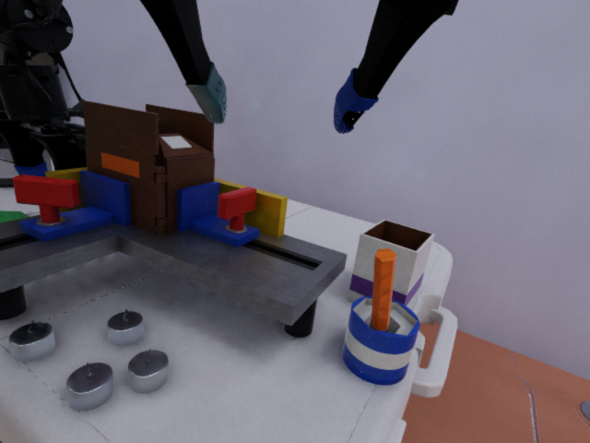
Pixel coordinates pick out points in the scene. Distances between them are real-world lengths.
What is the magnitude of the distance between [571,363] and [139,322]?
2.448 feet

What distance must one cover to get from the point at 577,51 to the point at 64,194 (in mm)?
707

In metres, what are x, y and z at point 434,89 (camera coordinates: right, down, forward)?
(0.261, -0.247, 0.626)

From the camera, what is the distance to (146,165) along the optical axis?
292mm

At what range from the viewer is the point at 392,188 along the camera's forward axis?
71.1 cm

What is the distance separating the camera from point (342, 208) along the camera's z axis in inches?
30.74

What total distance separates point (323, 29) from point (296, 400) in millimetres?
709

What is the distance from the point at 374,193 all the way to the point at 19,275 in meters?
0.622

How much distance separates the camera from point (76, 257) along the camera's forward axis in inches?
10.67

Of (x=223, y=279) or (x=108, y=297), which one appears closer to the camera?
(x=223, y=279)

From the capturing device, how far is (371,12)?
0.652 meters

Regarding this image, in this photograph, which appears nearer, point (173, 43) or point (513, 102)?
point (173, 43)

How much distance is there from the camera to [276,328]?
0.978 feet

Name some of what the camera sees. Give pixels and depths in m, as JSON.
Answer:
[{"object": "metal weight", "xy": [126, 332], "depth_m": 0.254}, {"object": "orange rod", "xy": [382, 306], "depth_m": 0.234}, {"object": "jig", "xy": [216, 233], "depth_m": 0.309}, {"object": "box", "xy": [117, 137], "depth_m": 0.300}, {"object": "striped cylindrical container", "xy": [388, 350], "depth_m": 0.238}]

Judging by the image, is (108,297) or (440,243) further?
(440,243)

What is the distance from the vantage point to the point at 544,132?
558mm

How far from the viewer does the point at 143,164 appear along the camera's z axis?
0.293m

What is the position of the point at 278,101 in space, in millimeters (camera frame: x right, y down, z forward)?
(-37, -284, 800)
